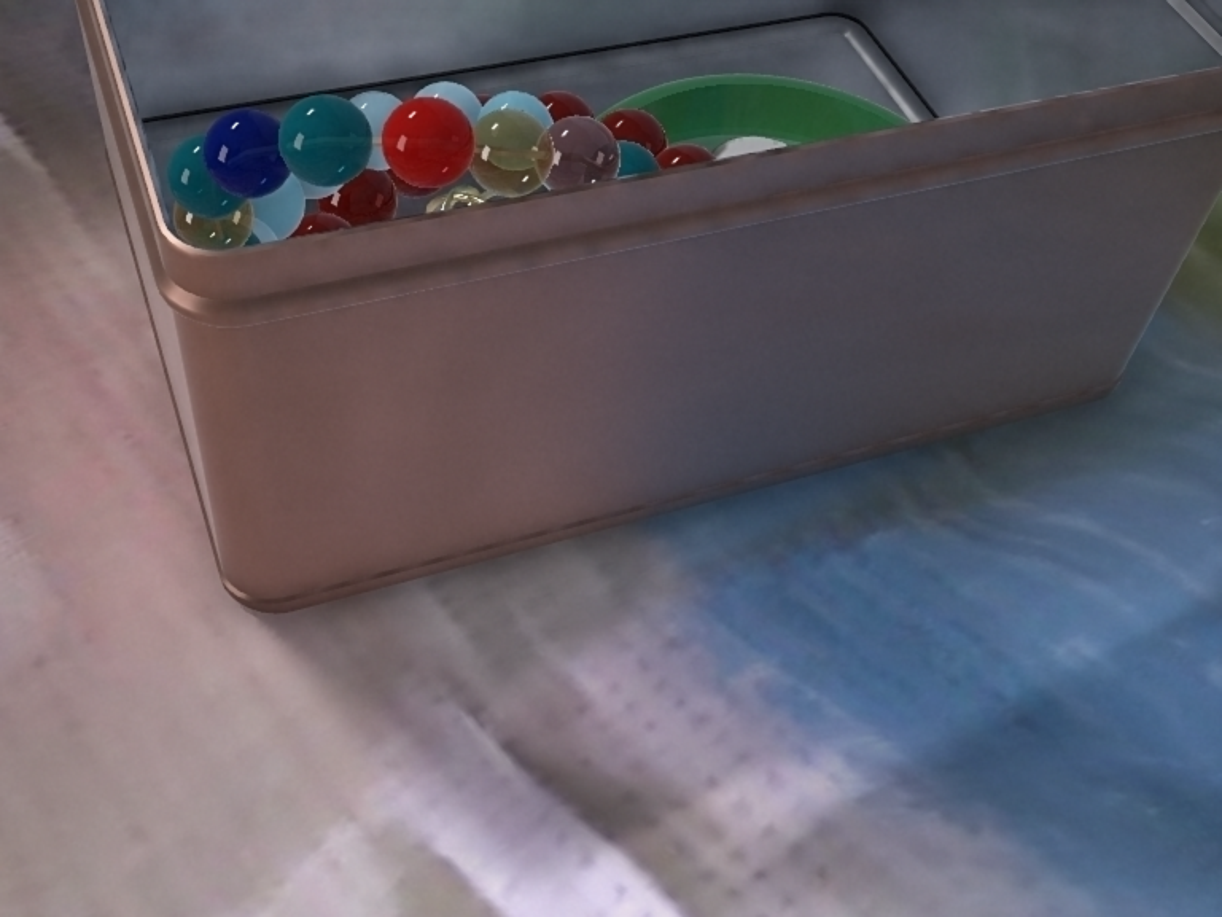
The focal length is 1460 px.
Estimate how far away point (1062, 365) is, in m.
0.227
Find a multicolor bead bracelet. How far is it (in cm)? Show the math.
Location: (342, 131)
Edge pixels: (170, 190), (582, 116)
Apparent size = sqrt((582 - 170)**2 + (190 - 116)**2) = 419 px
Real size ~ 4.6 cm
Distance = focal length * real size / apparent size = 1460 * 4.6 / 419 = 16.0 cm
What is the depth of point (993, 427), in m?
0.233
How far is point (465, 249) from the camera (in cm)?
16.0
